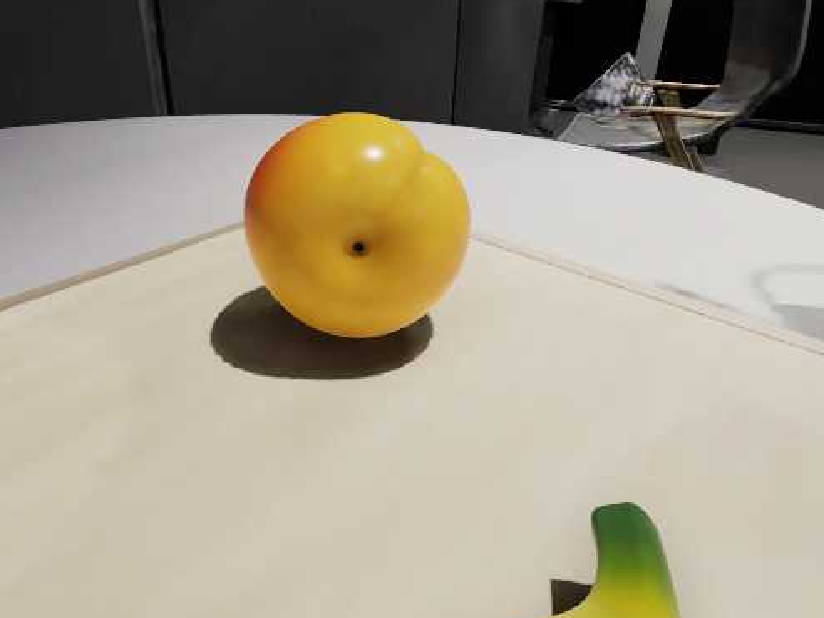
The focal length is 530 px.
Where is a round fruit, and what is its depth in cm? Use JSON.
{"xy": [335, 225], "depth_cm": 12.0}
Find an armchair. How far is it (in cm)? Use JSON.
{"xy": [672, 141], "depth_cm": 186.9}
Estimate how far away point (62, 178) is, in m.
0.449
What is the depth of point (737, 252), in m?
0.334
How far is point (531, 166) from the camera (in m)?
0.502
